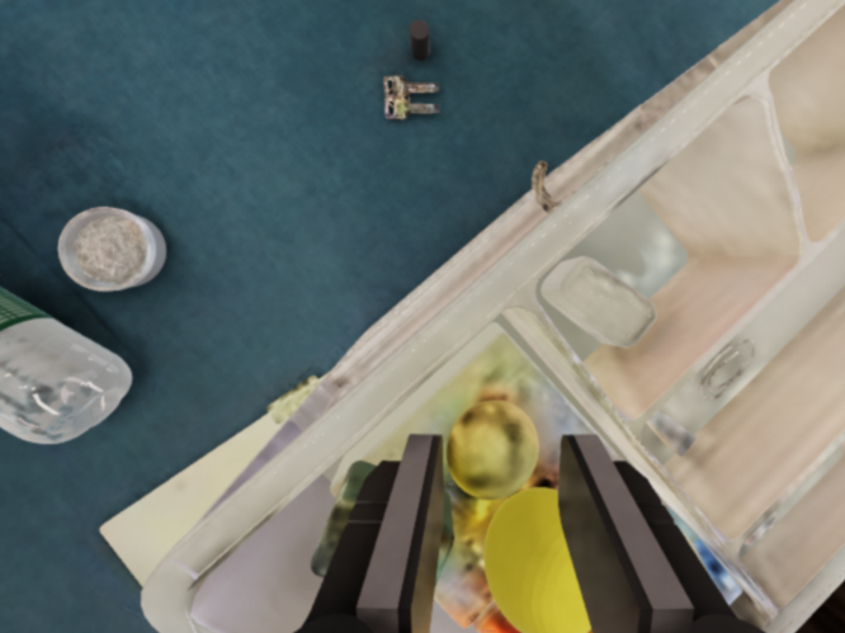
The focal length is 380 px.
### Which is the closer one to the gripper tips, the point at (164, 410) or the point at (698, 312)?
The point at (698, 312)

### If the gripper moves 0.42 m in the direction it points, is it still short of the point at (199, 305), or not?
No

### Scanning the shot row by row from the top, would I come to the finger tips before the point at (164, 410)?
No

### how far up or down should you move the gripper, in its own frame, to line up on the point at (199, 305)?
Down: 0.023 m

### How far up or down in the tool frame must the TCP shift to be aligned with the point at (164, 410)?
Down: 0.101 m

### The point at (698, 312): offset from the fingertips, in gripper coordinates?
Right: 0.058 m, up: 0.027 m, forward: 0.037 m

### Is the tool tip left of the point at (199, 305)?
No

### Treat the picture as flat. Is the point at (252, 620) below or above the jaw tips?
Below

